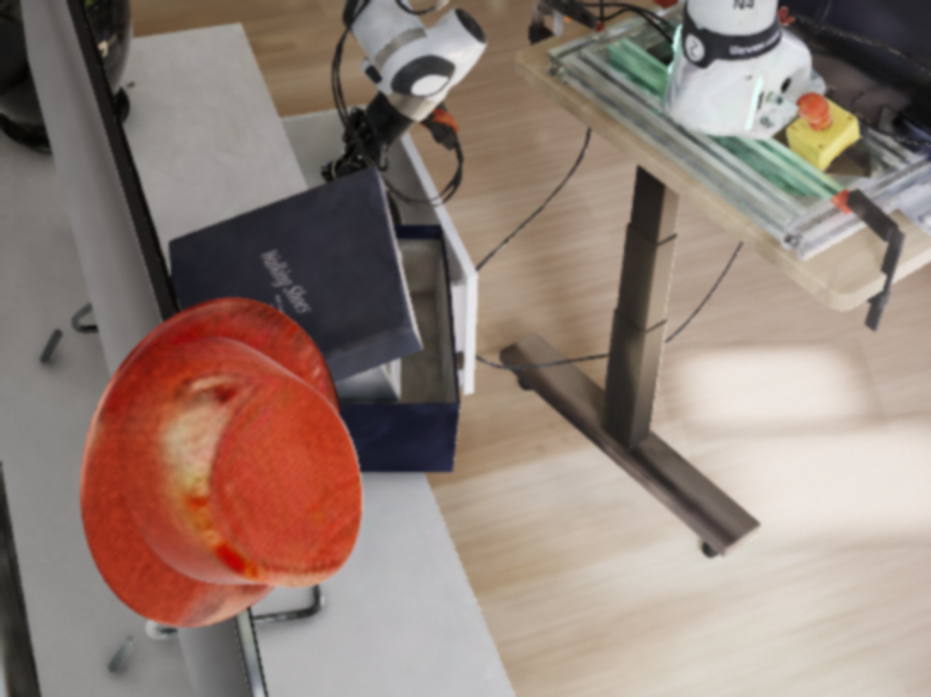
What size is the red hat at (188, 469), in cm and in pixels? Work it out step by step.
Actual span ≈ 17.8 cm
Opposite edges: (80, 505), (340, 419)
Apparent span = √((340 - 80)² + (505 - 419)²) = 274 px
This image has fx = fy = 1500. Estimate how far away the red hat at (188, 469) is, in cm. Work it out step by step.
Depth = focal length · actual span / apparent span = 1500 · 17.8 / 274 = 97.4 cm
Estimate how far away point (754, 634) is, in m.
2.35
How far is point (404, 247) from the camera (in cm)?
188.2
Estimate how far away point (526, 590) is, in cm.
237.6
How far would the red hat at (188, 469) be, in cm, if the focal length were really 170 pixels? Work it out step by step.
Depth = focal length · actual span / apparent span = 170 · 17.8 / 274 = 11.0 cm
